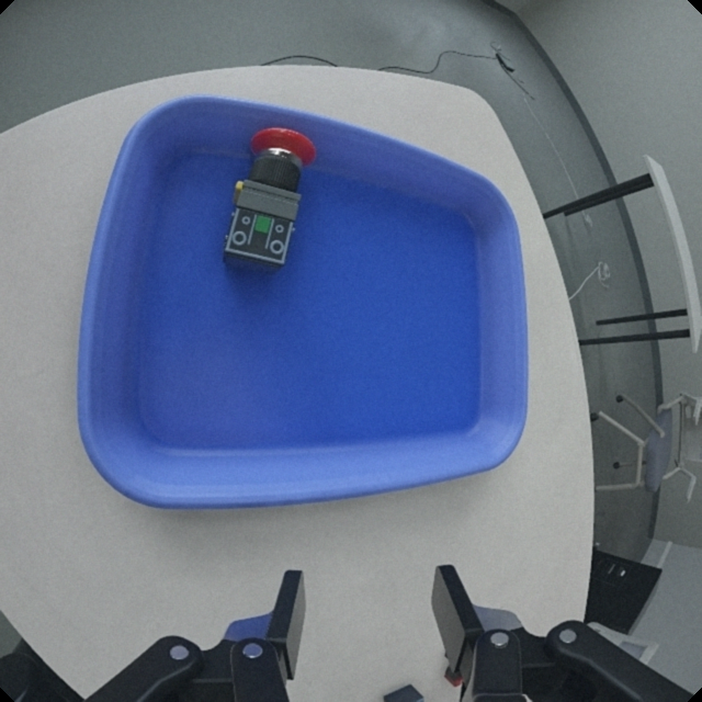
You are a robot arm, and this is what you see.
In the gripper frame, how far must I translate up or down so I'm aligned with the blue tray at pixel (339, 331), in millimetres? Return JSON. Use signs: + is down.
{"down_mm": -99}
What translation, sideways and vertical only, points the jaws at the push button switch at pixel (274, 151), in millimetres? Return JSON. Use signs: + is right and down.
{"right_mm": -48, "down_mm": -194}
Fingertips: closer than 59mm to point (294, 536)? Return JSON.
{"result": false}
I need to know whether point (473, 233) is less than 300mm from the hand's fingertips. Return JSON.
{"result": true}
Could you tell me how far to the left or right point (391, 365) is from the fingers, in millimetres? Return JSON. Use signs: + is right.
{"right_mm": 19}
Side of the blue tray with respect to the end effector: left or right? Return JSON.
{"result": "left"}
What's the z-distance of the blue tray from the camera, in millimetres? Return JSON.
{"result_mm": 200}
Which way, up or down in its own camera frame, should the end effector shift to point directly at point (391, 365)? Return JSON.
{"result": "up"}
